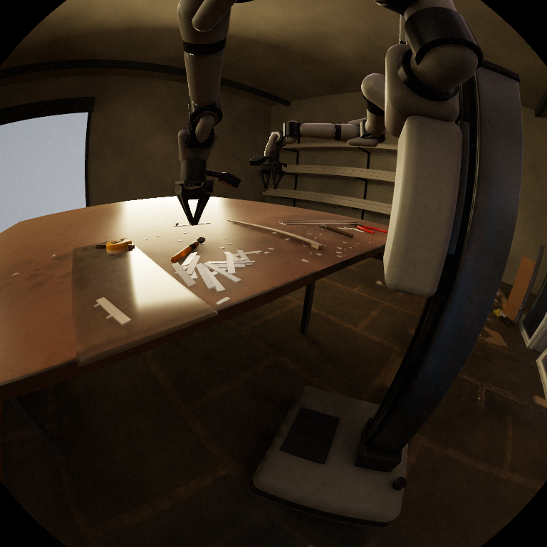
Q: distance from camera to the clear sheet at (x=140, y=278)?
A. 0.715 m
B. 3.161 m
C. 0.340 m
D. 1.503 m
A: C.
Q: What's the range from the camera to the yellow tape measure at (x=112, y=246)?
A. 0.238 m
B. 0.426 m
A: B.
Q: How far away from the viewer does the spot at (x=419, y=367) sit?
A. 1.034 m
B. 1.680 m
C. 0.636 m
D. 0.392 m
A: D.
Q: What's the range from the camera to the white plastic molding strip at (x=303, y=221)?
A. 0.463 m
B. 0.919 m
C. 0.234 m
D. 0.118 m
A: B.
